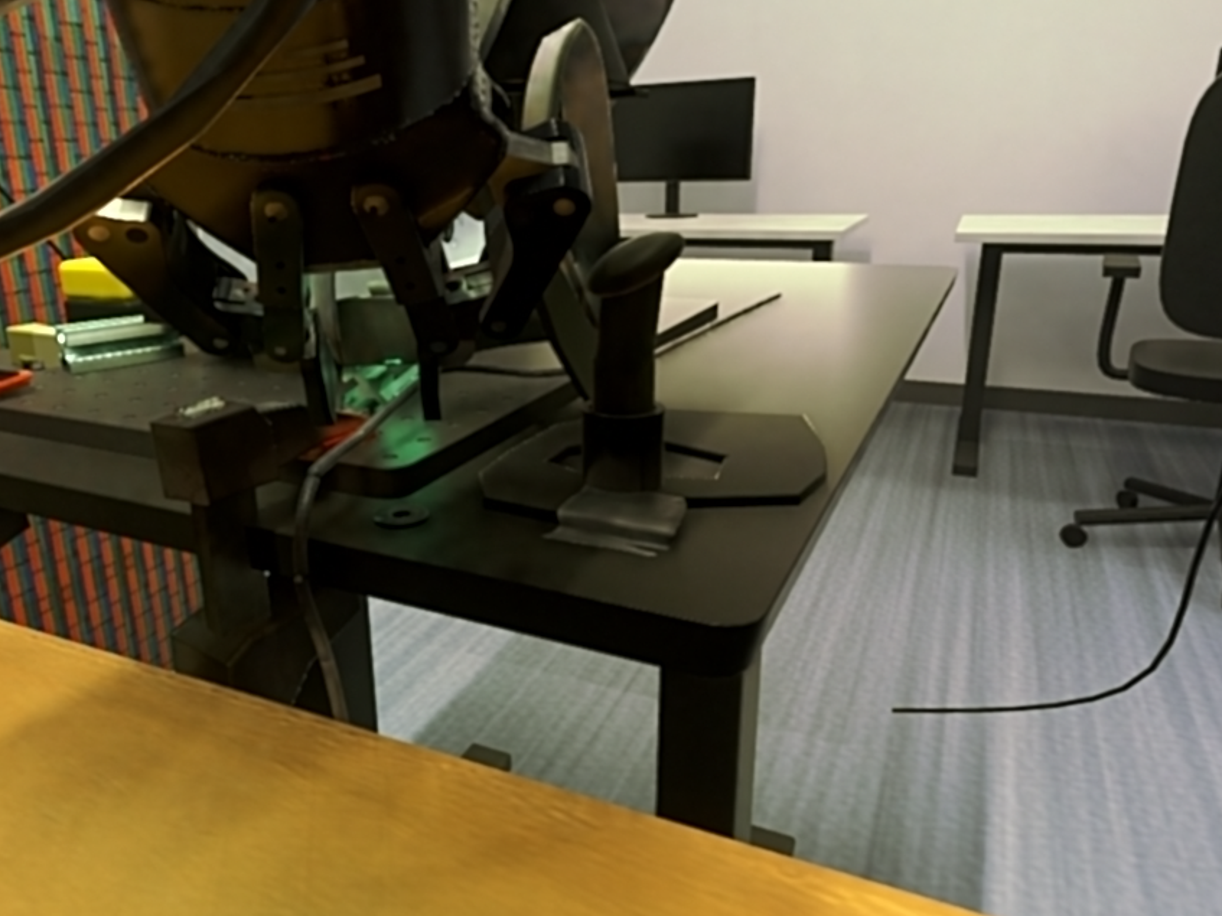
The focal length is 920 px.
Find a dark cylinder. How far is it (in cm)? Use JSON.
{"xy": [599, 274], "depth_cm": 31.5}
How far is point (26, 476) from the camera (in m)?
0.41
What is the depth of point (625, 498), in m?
0.34
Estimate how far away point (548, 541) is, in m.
0.32
